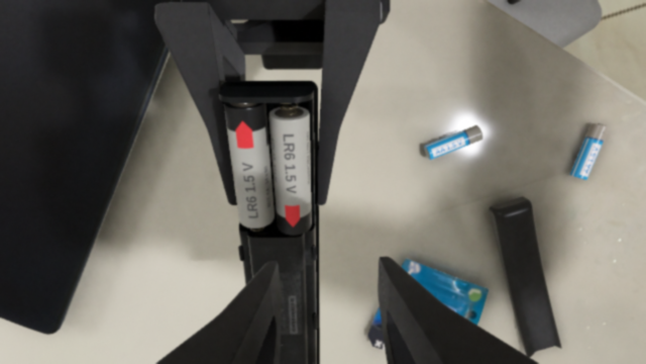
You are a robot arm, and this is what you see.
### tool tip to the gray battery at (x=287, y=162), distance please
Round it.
0.05 m

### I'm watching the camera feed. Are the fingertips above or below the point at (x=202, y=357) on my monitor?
above

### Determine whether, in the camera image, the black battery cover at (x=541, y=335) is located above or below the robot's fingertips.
below

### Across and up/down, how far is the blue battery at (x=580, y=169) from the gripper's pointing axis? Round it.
right 0.23 m and down 0.08 m

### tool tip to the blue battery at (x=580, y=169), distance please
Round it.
0.33 m

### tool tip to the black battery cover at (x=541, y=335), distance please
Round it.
0.36 m

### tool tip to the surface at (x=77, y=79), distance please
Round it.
0.31 m

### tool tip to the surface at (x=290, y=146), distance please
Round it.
0.05 m

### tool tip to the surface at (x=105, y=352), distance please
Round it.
0.39 m

